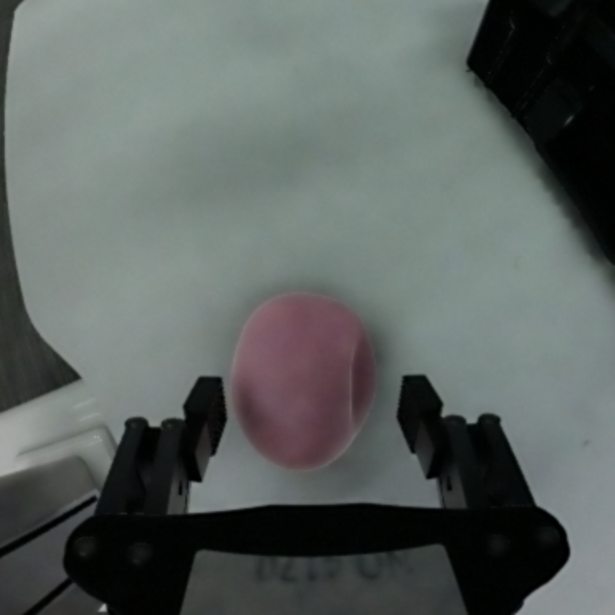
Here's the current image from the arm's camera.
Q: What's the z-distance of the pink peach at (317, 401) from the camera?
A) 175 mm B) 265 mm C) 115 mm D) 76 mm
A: C)
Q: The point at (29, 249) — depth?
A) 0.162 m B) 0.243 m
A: A)
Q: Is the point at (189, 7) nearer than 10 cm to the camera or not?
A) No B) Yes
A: A)
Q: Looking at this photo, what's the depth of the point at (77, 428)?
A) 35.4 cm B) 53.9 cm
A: B)
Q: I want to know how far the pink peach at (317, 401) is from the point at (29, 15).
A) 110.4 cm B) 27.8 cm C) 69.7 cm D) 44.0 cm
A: D)
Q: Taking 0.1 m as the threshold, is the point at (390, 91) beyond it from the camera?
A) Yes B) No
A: A)
